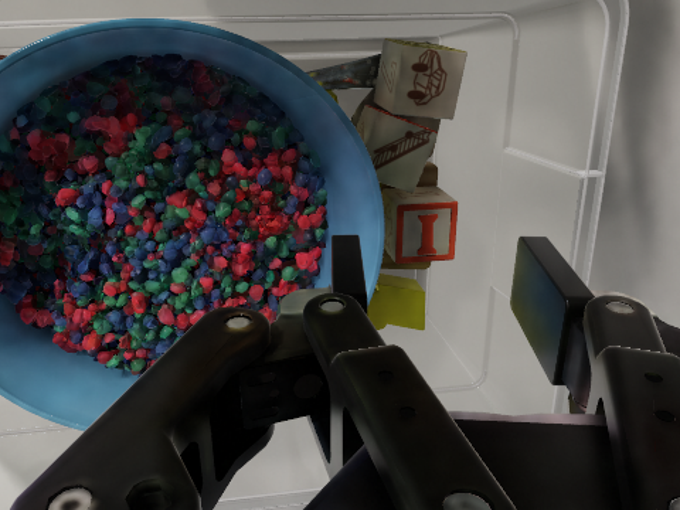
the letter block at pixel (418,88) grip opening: 3.9 cm
